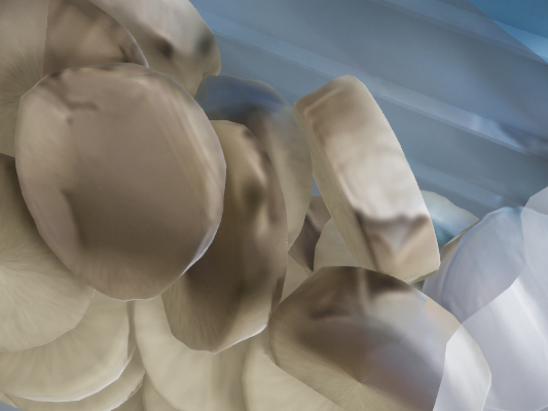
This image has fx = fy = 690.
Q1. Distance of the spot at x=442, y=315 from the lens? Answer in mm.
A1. 241

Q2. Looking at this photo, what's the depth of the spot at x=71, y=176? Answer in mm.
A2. 253

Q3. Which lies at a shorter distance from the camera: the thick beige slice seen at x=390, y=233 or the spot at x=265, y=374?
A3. thick beige slice seen at x=390, y=233

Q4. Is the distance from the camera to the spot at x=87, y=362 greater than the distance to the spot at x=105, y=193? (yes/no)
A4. yes

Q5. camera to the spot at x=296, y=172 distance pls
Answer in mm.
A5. 269

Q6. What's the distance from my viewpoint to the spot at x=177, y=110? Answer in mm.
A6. 235

